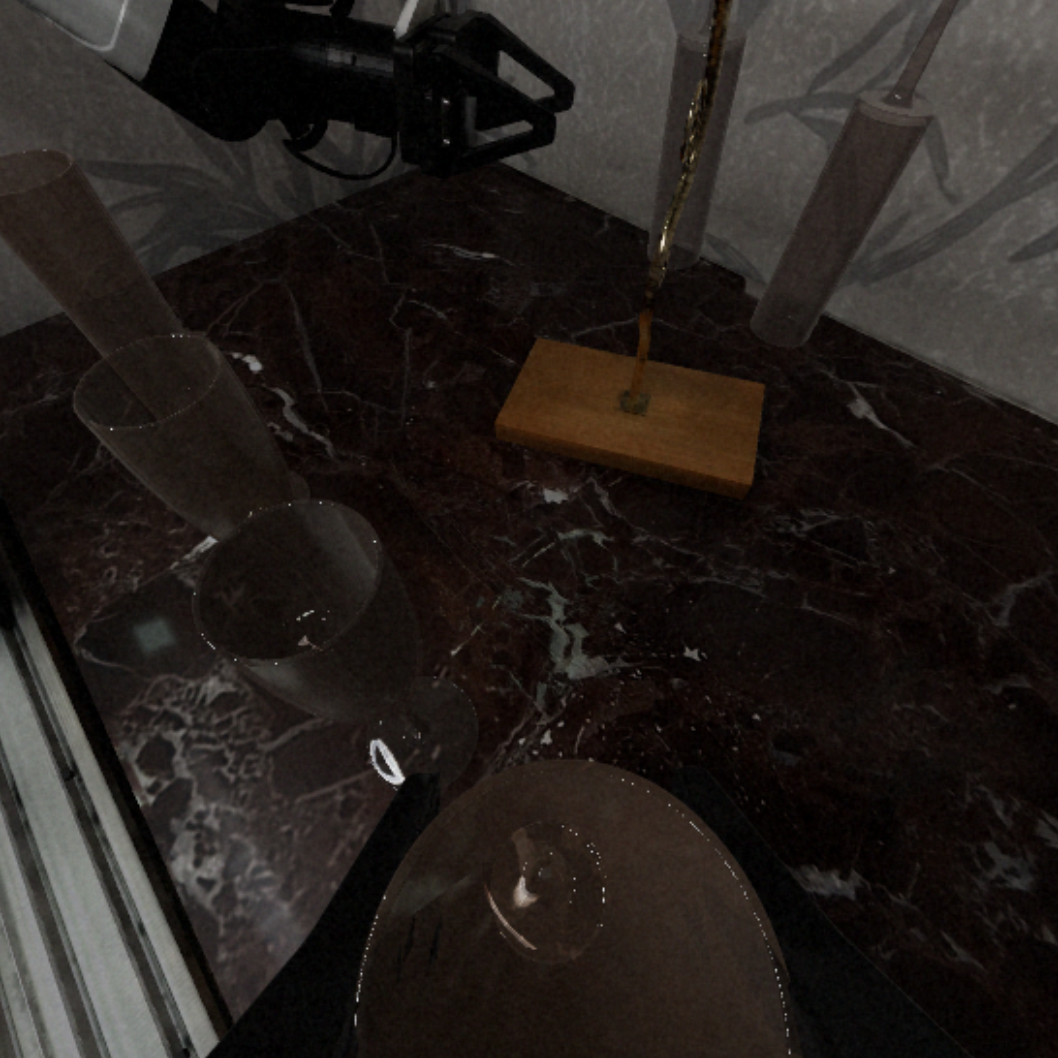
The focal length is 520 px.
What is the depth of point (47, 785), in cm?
31.0
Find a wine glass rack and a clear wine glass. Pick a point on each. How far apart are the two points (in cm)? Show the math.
Wine glass rack: pixel (638, 425), depth ≈ 43.6 cm
Clear wine glass: pixel (857, 173), depth ≈ 29.5 cm
Gap across the image ≈ 15.1 cm
Depth gap = 43.6 - 29.5 = 14.1 cm
Total distance = sqrt(gap across the image^2 + depth gap^2) = sqrt(15.1^2 + 14.1^2) = 20.7 cm
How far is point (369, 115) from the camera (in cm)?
36.6
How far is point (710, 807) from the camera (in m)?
0.079
